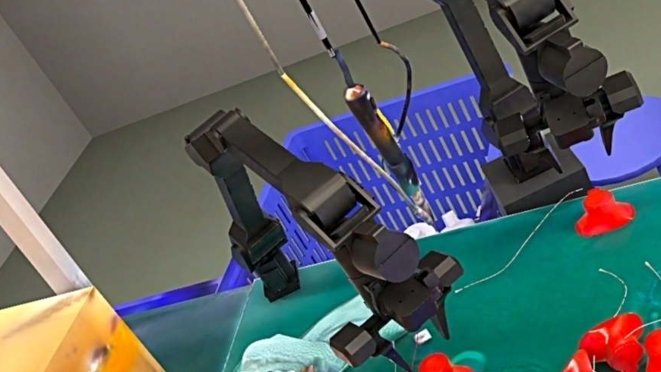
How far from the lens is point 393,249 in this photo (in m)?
0.958

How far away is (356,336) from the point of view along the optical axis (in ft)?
3.409

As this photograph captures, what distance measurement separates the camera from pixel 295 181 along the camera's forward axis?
1026mm

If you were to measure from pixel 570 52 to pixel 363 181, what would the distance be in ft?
4.354

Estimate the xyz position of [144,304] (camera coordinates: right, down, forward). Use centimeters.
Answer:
(-45.0, 28.8, 209.0)

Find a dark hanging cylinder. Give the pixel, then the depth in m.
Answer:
(357, 98), 1.137 m

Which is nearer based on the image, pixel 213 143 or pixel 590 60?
pixel 590 60

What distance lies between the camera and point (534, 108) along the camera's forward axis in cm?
133.9

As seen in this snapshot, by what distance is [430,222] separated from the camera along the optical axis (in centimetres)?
125.8

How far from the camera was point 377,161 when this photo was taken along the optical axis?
2249 millimetres

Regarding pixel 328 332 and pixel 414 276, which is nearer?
pixel 414 276

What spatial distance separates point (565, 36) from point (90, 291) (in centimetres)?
69.1

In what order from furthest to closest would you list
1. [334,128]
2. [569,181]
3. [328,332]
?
[569,181] > [328,332] > [334,128]

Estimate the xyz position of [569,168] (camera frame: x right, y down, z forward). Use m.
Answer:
(0.380, -0.027, 1.383)

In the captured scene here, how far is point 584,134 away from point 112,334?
2.215ft

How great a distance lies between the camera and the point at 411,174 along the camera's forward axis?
1.220 metres

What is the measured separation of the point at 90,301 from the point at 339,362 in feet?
1.186

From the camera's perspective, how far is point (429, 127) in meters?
2.151
